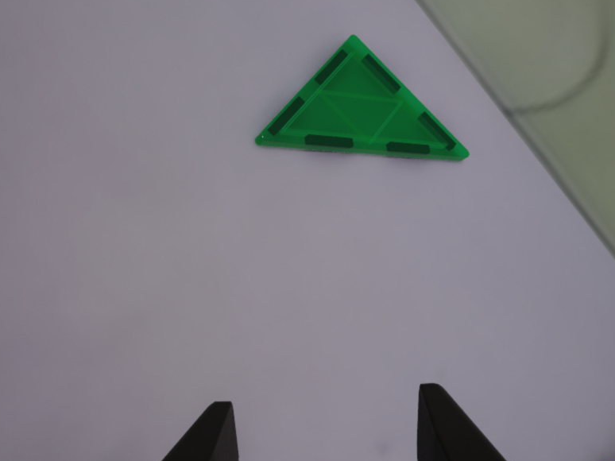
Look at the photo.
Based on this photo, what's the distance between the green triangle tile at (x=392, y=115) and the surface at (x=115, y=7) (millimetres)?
114 millimeters.
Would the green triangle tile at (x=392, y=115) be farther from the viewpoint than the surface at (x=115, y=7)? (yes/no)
Yes.
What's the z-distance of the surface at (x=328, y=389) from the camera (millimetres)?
256 millimeters.
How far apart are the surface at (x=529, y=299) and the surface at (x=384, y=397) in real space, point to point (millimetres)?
89 millimeters.
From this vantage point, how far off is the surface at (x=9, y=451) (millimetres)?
204 millimeters.
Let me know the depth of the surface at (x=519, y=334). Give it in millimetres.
306 millimeters.
